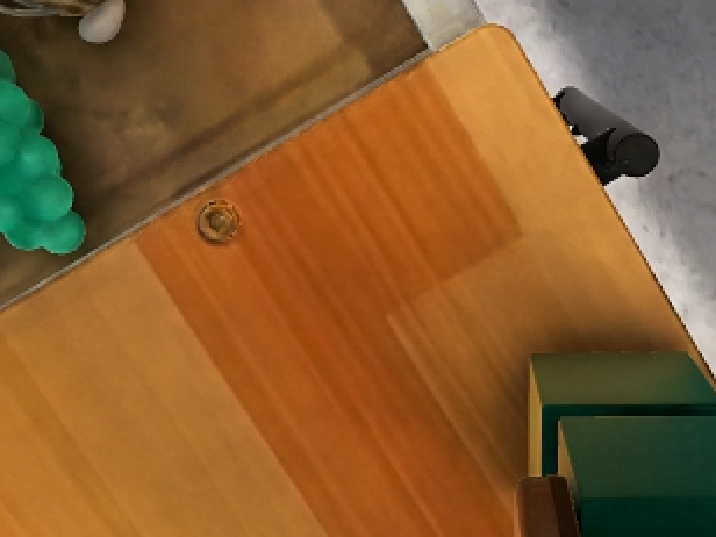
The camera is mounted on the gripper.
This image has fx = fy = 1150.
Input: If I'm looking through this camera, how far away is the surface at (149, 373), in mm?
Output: Estimated at 215 millimetres.
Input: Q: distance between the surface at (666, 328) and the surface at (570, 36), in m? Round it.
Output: Just about 0.57 metres.
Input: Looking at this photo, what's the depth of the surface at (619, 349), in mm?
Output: Estimated at 208 millimetres.
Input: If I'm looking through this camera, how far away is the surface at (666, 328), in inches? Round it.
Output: The camera is 8 inches from the surface at (666, 328).
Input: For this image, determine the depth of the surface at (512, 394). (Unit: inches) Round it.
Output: I'd say 8 inches.
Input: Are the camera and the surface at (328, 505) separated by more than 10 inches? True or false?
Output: False
